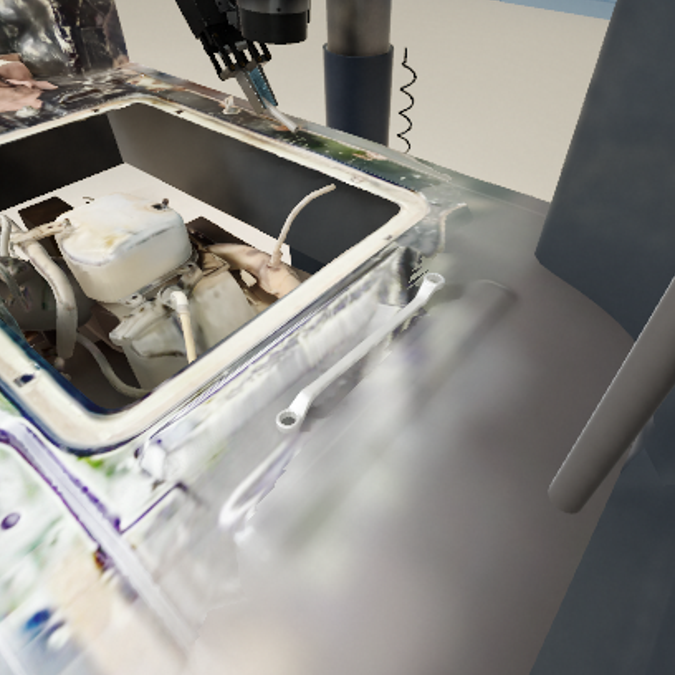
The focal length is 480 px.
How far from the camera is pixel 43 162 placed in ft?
3.847

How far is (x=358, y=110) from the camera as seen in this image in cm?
108.0

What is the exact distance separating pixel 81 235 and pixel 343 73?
662 mm

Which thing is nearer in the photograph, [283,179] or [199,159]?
[283,179]

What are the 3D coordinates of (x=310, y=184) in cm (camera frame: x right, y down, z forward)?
(-4.7, -28.2, 87.9)

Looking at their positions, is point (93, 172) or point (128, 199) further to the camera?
point (93, 172)

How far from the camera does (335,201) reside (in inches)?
33.86

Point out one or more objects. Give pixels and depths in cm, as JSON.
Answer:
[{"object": "silver ring wrench", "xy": [311, 392], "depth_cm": 38.1}, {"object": "off-white engine cover", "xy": [134, 262], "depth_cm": 68.3}]

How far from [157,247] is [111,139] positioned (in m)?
0.750

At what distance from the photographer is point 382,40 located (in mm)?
1009

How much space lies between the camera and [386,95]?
1.085 metres

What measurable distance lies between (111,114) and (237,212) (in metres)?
0.441

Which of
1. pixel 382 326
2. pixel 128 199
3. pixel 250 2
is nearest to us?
pixel 382 326

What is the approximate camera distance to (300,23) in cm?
52.5

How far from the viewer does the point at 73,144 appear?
1.203m

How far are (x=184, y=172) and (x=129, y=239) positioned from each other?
53.9 centimetres

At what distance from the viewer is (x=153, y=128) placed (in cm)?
112.3

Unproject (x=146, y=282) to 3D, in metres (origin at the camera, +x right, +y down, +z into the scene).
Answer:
(-0.272, -0.084, 0.712)
